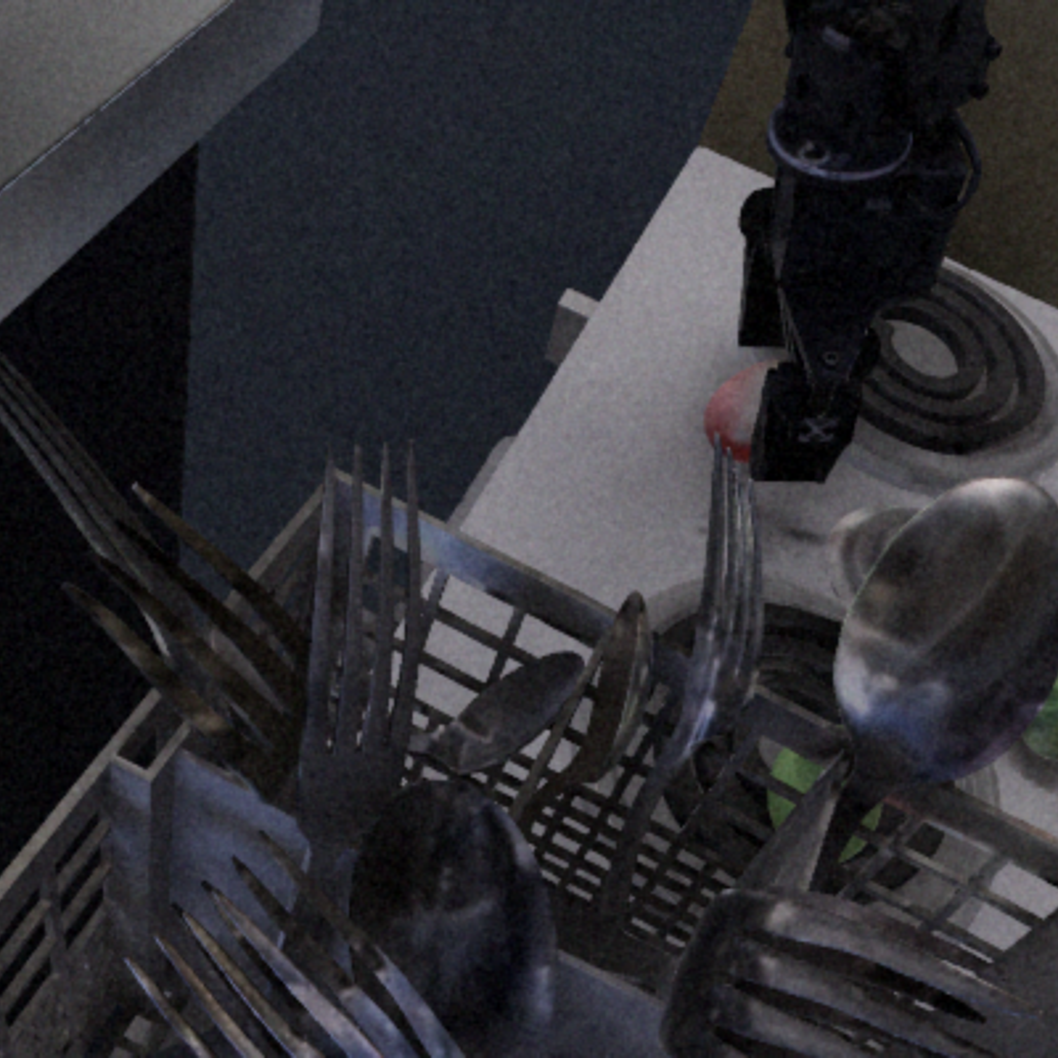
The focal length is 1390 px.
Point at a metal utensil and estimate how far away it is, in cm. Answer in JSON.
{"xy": [358, 940], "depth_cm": 20.4}
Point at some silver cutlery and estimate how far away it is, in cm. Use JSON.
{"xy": [681, 1027], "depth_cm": 20.6}
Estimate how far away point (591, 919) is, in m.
0.300
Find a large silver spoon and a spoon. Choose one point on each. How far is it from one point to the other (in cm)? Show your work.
Large silver spoon: pixel (990, 638), depth ≈ 24.8 cm
Spoon: pixel (532, 686), depth ≈ 29.2 cm
Offset in the image plane ≈ 8.3 cm
Depth offset = 29.2 − 24.8 = 4.4 cm
Straight-line distance = √(offset in the image plane² + depth offset²) = √(8.3² + 4.4²) = 9.4 cm
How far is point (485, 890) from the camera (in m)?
0.228
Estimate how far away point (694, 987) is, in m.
0.207
